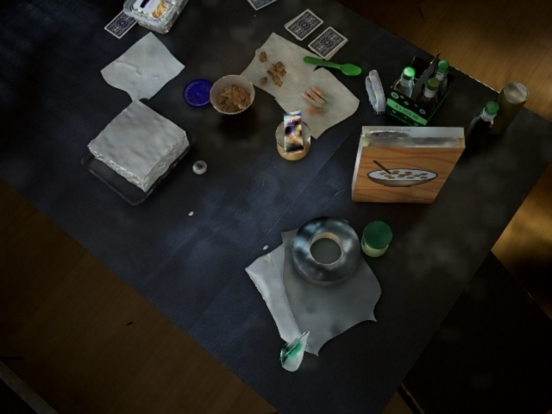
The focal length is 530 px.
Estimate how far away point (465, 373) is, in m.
1.38
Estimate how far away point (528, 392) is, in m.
1.35
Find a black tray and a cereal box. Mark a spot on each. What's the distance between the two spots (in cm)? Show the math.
Black tray: at (132, 197), depth ≈ 128.3 cm
Cereal box: at (388, 160), depth ≈ 105.6 cm
Offset in the image plane ≈ 57.8 cm
Depth offset = 128.3 - 105.6 = 22.7 cm
Total distance = √(offset in the image plane² + depth offset²) = √(57.8² + 22.7²) = 62.1 cm
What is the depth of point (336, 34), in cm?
144.3
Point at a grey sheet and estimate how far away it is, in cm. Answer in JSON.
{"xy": [307, 303], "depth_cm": 119.1}
